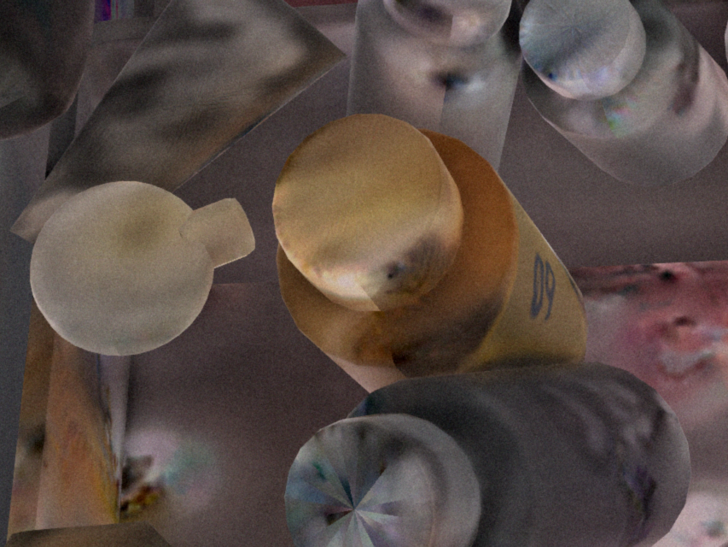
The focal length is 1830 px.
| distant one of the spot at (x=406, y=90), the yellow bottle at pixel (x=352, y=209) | spot at (x=406, y=90) |
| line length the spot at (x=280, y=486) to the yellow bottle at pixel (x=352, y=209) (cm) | 12 |
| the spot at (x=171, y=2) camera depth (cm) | 34 |
